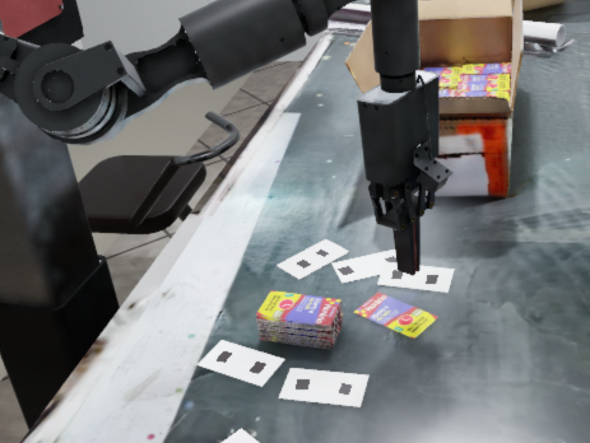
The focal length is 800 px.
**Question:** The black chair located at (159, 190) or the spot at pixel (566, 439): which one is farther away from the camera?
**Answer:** Farther: the black chair located at (159, 190)

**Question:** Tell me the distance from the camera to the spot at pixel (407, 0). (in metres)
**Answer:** I'd say 0.769 meters.

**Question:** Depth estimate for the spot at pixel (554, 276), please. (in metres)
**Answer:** 1.007 meters, roughly.

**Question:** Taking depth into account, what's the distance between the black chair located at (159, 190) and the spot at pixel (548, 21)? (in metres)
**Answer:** It's about 1.022 meters.

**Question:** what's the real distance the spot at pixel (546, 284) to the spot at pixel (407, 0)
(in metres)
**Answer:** They're about 0.419 meters apart.

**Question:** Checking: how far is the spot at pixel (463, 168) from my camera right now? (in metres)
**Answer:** The spot at pixel (463, 168) sits about 1.181 meters away.

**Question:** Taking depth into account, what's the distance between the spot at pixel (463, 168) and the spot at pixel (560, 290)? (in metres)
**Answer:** Best guess: 0.268 meters.

